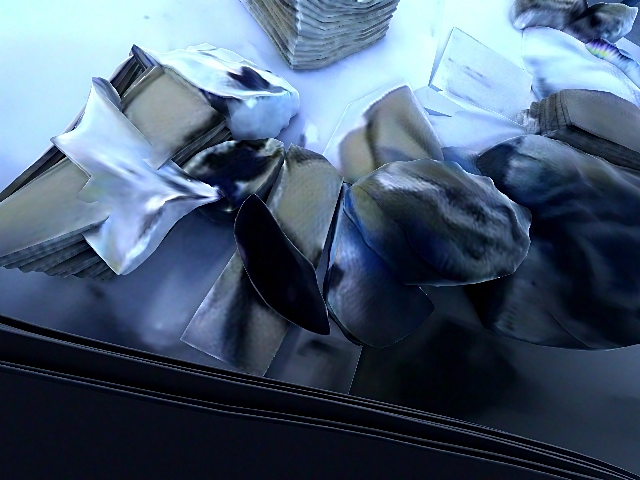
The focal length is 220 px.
The spot at pixel 75,432 appears at a camera distance of 2.4 inches.
Relative to the camera, the black offcut near 293,277 sits at a depth of 7.1 inches.
The actual distance between the black offcut near 293,277 and the spot at pixel 182,477 is close to 4.9 inches.
Of the spot at pixel 202,315 and the spot at pixel 313,407, the one with the larger depth is the spot at pixel 202,315.
Between the spot at pixel 440,437 and the spot at pixel 478,194, the greater distance from the camera belongs to the spot at pixel 478,194.
Between the spot at pixel 182,477 and the spot at pixel 495,189, the nearer to the camera turns out to be the spot at pixel 182,477.
